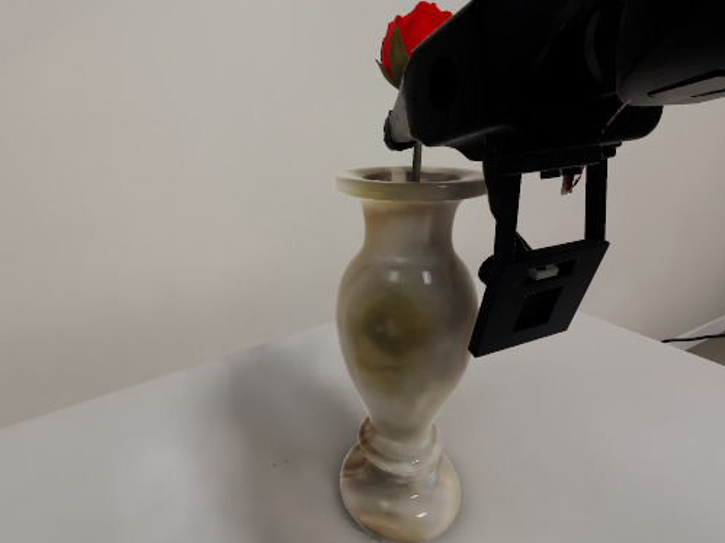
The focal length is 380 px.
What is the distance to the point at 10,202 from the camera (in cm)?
49.4

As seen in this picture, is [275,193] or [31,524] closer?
[31,524]

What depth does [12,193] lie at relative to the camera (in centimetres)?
49.2

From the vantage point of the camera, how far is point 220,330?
2.331 ft

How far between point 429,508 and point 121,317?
59.9 centimetres

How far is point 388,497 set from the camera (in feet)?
0.73

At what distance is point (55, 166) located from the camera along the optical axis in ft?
1.66

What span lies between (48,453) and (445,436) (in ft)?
0.96

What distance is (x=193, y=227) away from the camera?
626mm

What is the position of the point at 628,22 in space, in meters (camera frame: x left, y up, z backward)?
(-0.050, 0.047, -0.072)

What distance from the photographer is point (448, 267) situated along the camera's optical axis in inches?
6.83

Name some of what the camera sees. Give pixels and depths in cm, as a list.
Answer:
- marble vase (393, 278): 16.8 cm

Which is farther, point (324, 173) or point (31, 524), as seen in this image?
point (324, 173)

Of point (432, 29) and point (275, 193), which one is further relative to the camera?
point (275, 193)

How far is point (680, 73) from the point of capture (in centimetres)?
7.5

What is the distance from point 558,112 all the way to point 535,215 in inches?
40.77

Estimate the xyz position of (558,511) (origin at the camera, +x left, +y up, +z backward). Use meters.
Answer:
(-0.115, -0.142, -0.241)

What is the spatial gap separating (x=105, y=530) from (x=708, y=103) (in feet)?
5.92
